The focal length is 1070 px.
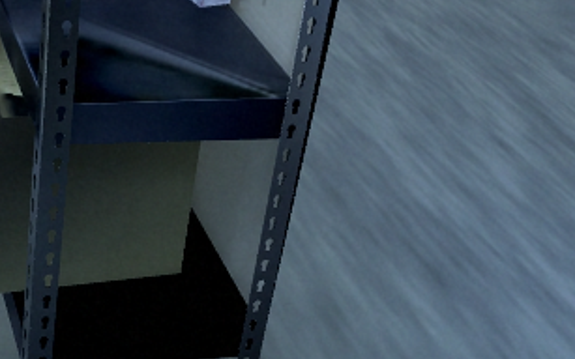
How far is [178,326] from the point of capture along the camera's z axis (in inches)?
63.36

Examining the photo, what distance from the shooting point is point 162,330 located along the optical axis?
1.59 metres

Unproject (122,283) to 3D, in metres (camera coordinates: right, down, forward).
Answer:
(-0.259, 0.164, 1.671)

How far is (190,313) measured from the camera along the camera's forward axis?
1640 millimetres

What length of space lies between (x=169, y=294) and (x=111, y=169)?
0.24 m

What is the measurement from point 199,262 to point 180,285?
0.07 metres

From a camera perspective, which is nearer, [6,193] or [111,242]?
[6,193]

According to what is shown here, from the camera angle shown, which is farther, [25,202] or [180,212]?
[180,212]

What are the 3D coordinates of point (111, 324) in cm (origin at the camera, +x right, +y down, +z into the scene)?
(-26.2, 21.7, 158.3)

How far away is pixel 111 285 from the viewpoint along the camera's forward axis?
1661 mm

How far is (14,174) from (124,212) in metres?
0.19

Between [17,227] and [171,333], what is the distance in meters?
0.28

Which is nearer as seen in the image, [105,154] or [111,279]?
[105,154]

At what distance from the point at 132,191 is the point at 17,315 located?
9.91 inches

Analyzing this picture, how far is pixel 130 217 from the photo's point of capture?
5.288 feet

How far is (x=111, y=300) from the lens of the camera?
1631 mm

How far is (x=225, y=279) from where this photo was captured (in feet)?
5.67

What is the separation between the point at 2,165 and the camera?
1468 mm

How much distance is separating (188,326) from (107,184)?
250 millimetres

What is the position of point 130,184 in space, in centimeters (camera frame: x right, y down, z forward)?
(-23.3, 0.7, 157.7)

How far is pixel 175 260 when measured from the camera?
5.567 ft
